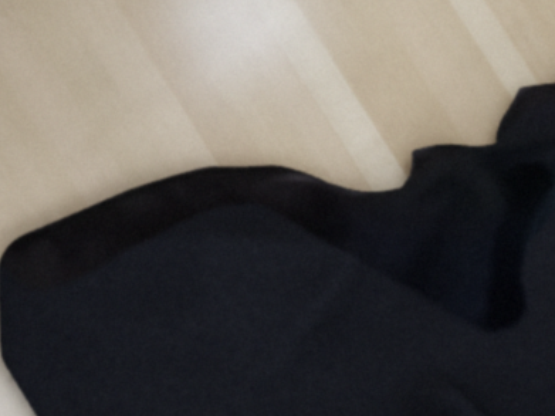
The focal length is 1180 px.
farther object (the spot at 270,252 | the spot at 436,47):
spot at 436,47
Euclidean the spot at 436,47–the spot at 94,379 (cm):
32.0
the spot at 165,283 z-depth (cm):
61.4
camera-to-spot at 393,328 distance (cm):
61.6
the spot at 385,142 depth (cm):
73.1
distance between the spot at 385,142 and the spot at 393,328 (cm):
15.5
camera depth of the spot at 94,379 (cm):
59.9
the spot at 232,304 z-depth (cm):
60.6
